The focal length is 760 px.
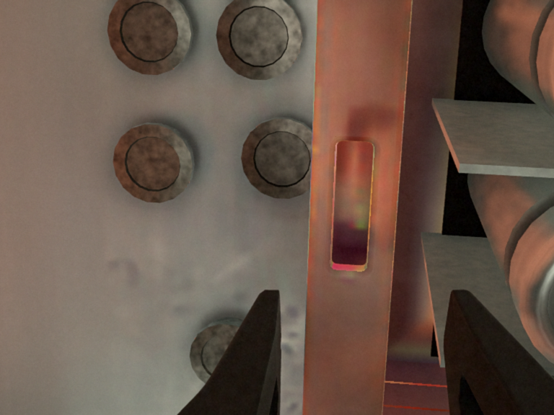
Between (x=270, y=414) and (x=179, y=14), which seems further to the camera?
(x=179, y=14)

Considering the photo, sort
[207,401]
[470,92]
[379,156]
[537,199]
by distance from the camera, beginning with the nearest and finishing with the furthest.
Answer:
[207,401] → [379,156] → [537,199] → [470,92]

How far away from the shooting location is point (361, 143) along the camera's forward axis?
0.134m

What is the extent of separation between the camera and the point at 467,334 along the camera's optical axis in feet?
0.379

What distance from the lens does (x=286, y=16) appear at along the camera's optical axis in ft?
0.678

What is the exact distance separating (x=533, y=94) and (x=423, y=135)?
7.0 cm

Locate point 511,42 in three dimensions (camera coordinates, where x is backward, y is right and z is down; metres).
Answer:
(-0.156, 0.049, -0.035)

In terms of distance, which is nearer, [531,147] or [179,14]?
[531,147]

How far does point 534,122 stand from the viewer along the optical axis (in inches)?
7.00

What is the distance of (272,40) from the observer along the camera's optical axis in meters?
0.210

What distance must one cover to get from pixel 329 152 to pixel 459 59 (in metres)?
0.099

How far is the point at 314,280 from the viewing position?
0.128 m

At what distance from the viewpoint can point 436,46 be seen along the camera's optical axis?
0.677 feet

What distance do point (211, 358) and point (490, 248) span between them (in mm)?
94

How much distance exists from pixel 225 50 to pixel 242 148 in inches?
1.12

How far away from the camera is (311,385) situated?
0.134m

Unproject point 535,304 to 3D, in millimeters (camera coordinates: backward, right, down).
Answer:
(-130, 45, 17)
